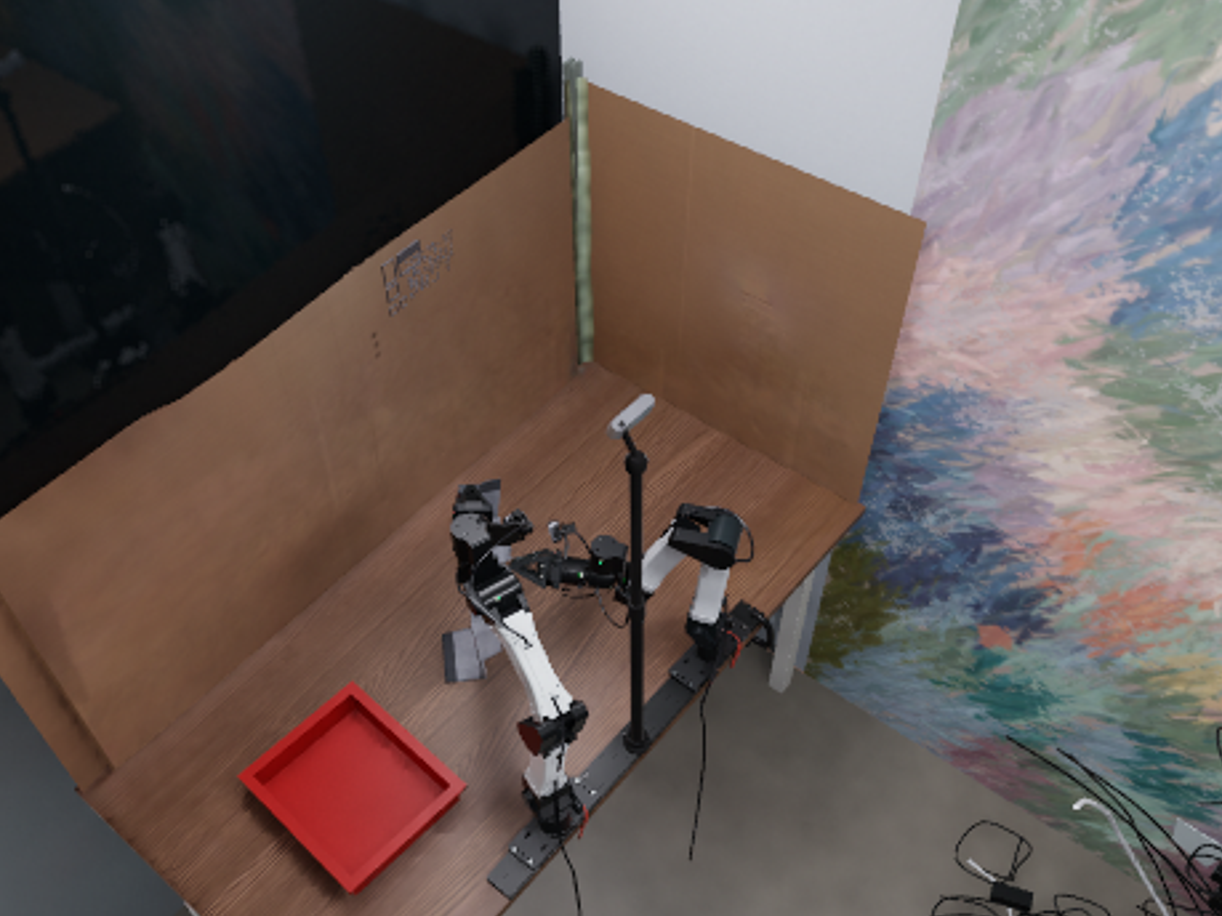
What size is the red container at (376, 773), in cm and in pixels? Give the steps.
Actual span ~ 29.6 cm
Opposite edges: (296, 838), (406, 732)
Span in the image = sqrt((406 - 296)**2 + (838 - 732)**2) = 153 px
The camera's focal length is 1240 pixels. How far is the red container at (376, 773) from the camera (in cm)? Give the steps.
Distance = focal length * actual span / span in the image = 1240 * 29.6 / 153 = 239.9 cm
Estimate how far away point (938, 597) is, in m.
2.850
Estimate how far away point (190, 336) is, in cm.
218.5
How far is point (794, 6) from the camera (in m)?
2.139
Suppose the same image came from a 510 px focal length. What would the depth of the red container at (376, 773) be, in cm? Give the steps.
Distance = focal length * actual span / span in the image = 510 * 29.6 / 153 = 98.7 cm
